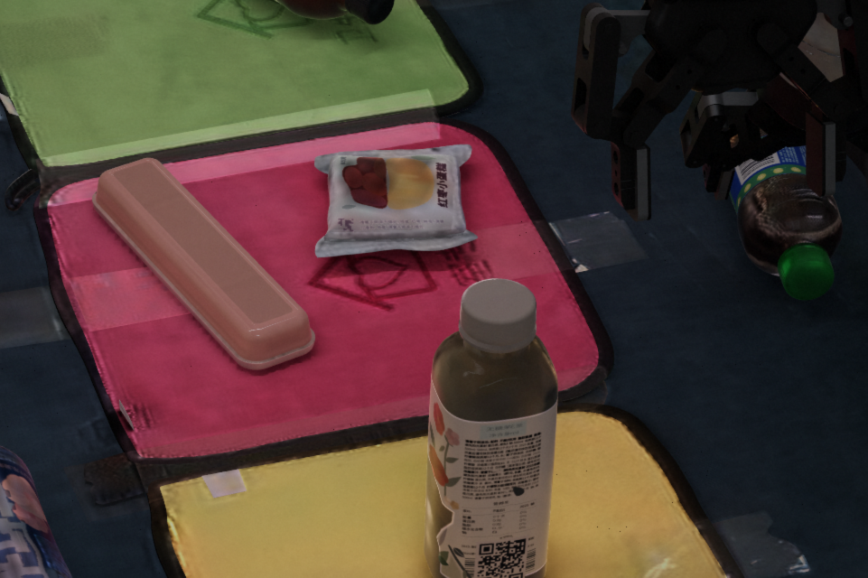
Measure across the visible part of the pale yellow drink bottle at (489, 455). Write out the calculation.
Real size ≈ 6.7 cm
Endpoints: (427, 453), (554, 459)
Apparent size = √((554 - 427)² + (459 - 453)²) = 127 px
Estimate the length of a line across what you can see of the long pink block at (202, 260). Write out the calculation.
Real size ≈ 4.6 cm
Endpoints: (175, 287), (230, 234)
Apparent size = √((230 - 175)² + (287 - 234)²) = 76 px
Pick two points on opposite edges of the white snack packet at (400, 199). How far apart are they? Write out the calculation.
Real size ≈ 8.0 cm
Endpoints: (329, 204), (460, 196)
Apparent size = √((460 - 329)² + (204 - 196)²) = 131 px
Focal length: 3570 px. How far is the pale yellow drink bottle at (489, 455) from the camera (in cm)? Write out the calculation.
Distance from the camera = focal length × real size / apparent size = 3570 × 6.7 / 127 = 188.3 cm
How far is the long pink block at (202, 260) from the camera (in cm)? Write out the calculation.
Distance from the camera = focal length × real size / apparent size = 3570 × 4.6 / 76 = 216.1 cm
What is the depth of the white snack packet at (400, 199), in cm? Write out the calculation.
Distance from the camera = focal length × real size / apparent size = 3570 × 8.0 / 131 = 218.0 cm
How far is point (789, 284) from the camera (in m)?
2.082
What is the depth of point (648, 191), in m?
1.682
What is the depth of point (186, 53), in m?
2.319
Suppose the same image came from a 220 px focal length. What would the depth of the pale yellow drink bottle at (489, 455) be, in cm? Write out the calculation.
Distance from the camera = focal length × real size / apparent size = 220 × 6.7 / 127 = 11.6 cm
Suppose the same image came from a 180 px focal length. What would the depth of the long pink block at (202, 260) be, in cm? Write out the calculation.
Distance from the camera = focal length × real size / apparent size = 180 × 4.6 / 76 = 10.9 cm
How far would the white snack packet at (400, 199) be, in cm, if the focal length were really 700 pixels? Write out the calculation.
Distance from the camera = focal length × real size / apparent size = 700 × 8.0 / 131 = 42.7 cm
